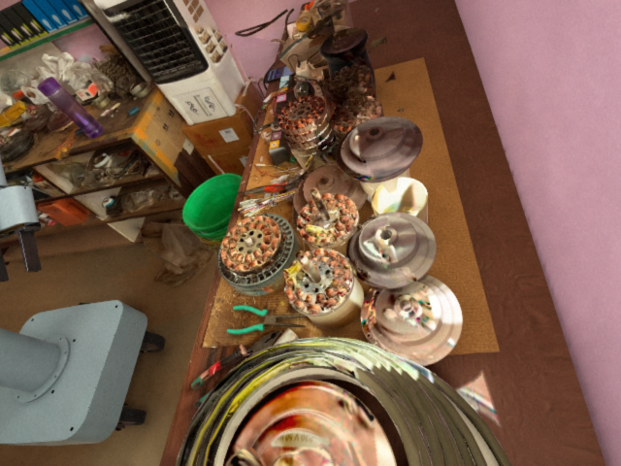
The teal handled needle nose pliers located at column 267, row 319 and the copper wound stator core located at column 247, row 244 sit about 16 cm from each other.
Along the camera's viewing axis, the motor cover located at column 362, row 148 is 62 cm out.
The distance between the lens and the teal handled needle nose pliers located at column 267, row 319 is 65 cm.
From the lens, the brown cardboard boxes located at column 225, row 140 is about 164 cm away.
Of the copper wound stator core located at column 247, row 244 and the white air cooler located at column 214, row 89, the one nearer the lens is the copper wound stator core.
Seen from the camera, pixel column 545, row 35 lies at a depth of 45 cm.
